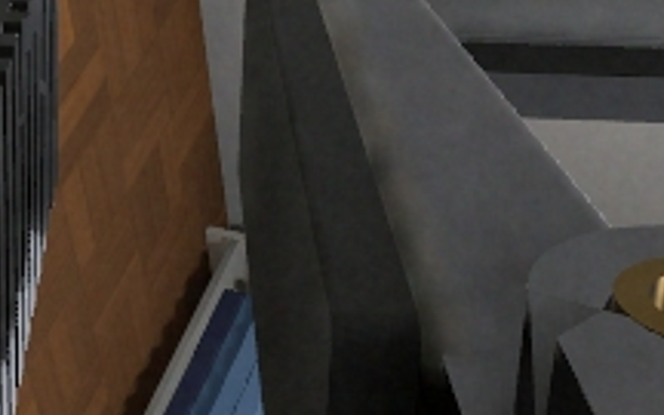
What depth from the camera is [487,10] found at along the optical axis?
15.4cm

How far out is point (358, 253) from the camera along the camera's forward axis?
57 millimetres

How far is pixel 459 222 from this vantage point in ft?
0.192

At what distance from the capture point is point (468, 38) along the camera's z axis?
0.154 m

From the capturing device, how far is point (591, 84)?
0.157m

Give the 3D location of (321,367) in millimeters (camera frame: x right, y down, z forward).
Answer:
(0, 6, 56)

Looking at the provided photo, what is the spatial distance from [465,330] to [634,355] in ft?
0.037

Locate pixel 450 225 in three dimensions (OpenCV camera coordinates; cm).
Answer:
(0.4, 0.1, 5.8)

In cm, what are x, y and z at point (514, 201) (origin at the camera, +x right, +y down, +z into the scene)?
(0.7, 0.0, 6.1)

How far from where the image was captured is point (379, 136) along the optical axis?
0.067 meters

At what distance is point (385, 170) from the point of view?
64mm

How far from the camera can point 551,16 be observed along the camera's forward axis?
0.154 m

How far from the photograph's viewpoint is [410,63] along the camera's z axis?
0.250 ft
